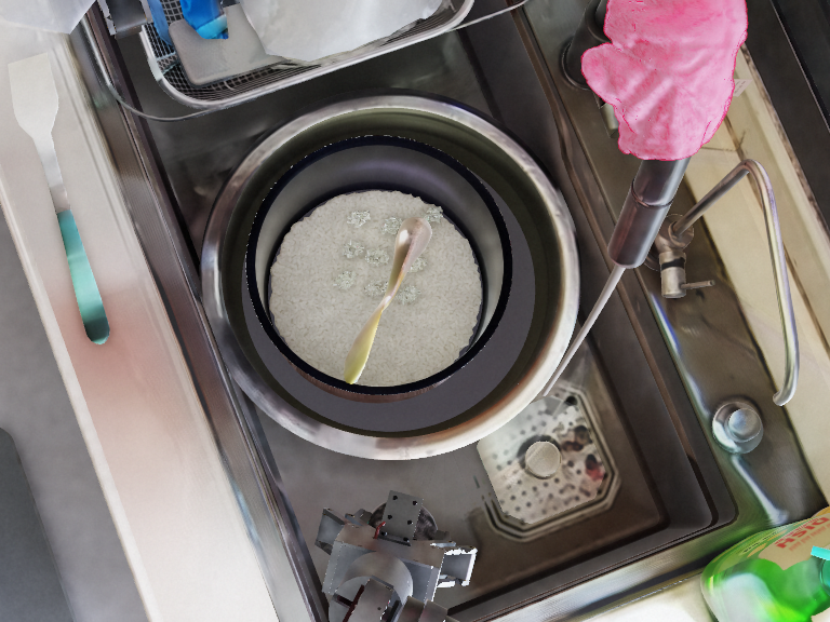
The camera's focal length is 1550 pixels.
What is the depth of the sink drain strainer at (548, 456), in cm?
149.4
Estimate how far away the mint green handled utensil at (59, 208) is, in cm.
133.9
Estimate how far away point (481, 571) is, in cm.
145.8
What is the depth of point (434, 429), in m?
1.457
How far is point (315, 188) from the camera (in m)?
1.460
